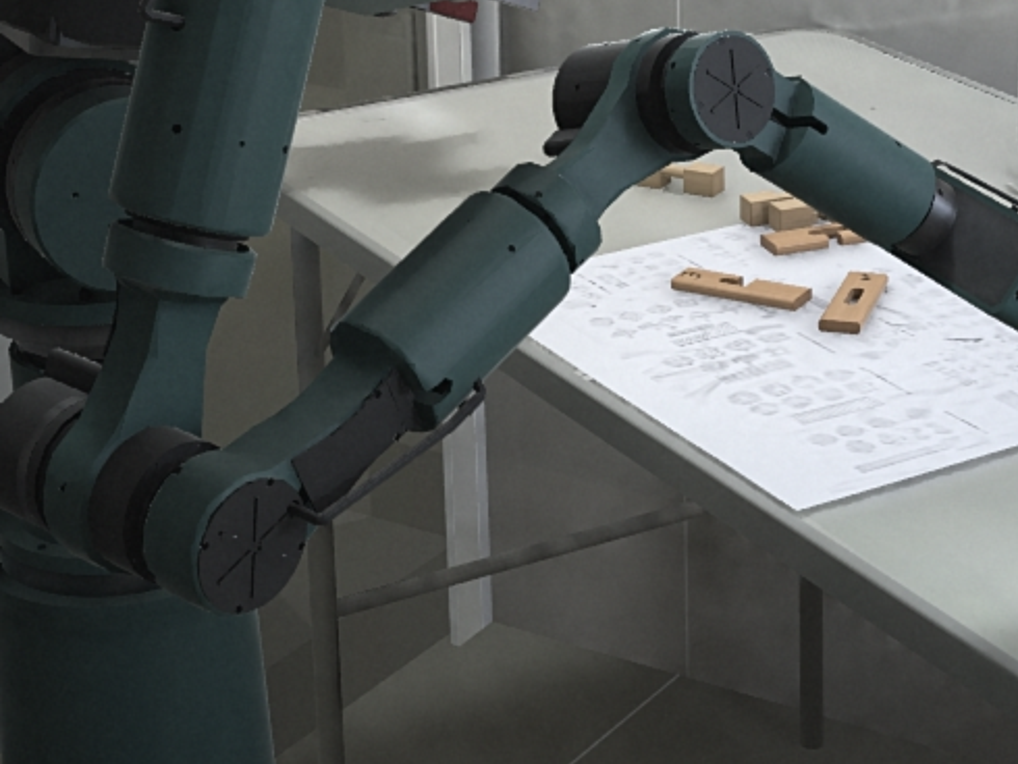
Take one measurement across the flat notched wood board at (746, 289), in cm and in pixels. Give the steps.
Real span: about 9.6 cm
Edge pixels: (673, 277), (810, 301)
Span in pixels = sqrt((810 - 673)^2 + (301 - 277)^2) = 139 px
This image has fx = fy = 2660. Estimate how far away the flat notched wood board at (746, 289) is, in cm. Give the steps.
Depth = focal length * real span / span in pixels = 2660 * 9.6 / 139 = 183.7 cm
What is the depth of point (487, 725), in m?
2.66
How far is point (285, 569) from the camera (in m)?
1.04
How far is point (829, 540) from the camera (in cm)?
144.7
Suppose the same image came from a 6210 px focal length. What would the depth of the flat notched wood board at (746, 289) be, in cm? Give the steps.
Depth = focal length * real span / span in pixels = 6210 * 9.6 / 139 = 428.9 cm
